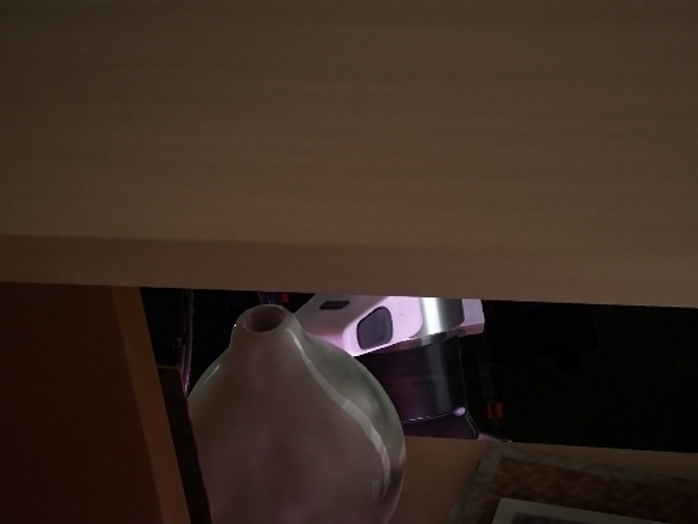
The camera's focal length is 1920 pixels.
hey which is further back, pixel 319,378 or pixel 181,165 Answer: Pixel 319,378
Which is nearer in depth, pixel 336,448 or pixel 555,103? Answer: Pixel 555,103
How far back from the lens is pixel 216,466? Answer: 0.79 meters
